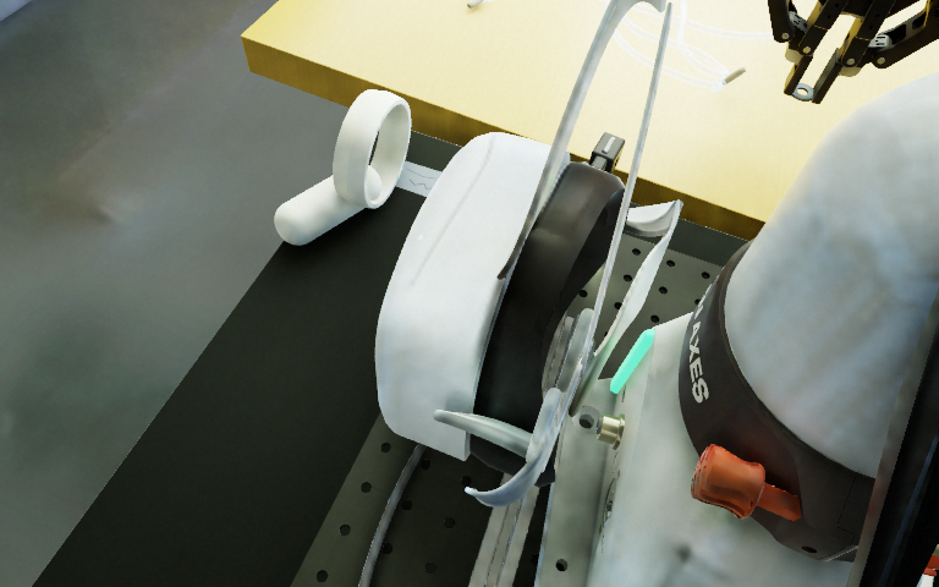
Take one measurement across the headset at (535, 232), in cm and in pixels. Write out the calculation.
True size ~ 13.8 cm
Edge pixels: (435, 182), (649, 289)
Size in the image = sqrt((649 - 435)**2 + (289 - 182)**2) = 239 px
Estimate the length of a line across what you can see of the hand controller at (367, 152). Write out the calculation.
True size ~ 12.4 cm
Edge pixels: (303, 244), (405, 100)
Size in the image = sqrt((405 - 303)**2 + (244 - 100)**2) = 176 px
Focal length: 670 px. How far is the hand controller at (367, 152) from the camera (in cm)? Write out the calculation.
Depth = focal length * true size / size in the image = 670 * 12.4 / 176 = 47.2 cm
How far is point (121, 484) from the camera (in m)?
0.38
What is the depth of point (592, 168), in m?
0.37
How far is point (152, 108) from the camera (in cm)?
196.0
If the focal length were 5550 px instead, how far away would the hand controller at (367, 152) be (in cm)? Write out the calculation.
Depth = focal length * true size / size in the image = 5550 * 12.4 / 176 = 391.0 cm
